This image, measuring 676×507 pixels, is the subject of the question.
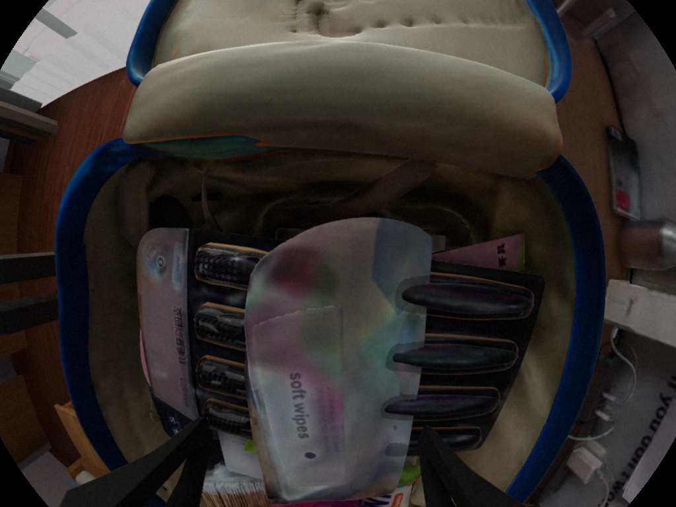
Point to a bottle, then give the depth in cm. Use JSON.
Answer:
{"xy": [637, 236], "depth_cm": 16.7}

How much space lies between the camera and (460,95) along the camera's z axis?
0.071 metres

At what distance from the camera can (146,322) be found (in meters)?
0.130

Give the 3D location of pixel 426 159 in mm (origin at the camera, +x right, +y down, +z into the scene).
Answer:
(40, -42, 109)

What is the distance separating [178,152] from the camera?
0.104m

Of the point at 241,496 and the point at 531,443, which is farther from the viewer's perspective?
the point at 241,496

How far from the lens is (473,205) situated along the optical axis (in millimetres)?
174

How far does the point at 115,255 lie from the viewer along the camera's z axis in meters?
0.135

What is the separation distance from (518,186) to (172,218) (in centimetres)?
21.8

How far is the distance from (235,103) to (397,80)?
56 millimetres

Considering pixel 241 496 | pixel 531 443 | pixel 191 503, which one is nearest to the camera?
pixel 191 503

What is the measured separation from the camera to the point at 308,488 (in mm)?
109

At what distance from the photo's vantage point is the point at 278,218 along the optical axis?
0.509 ft

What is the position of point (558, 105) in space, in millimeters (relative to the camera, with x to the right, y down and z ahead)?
(252, -169, 195)

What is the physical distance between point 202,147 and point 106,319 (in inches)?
5.90

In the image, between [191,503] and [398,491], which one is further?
[398,491]

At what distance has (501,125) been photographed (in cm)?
7.1

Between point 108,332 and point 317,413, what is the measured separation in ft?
0.537
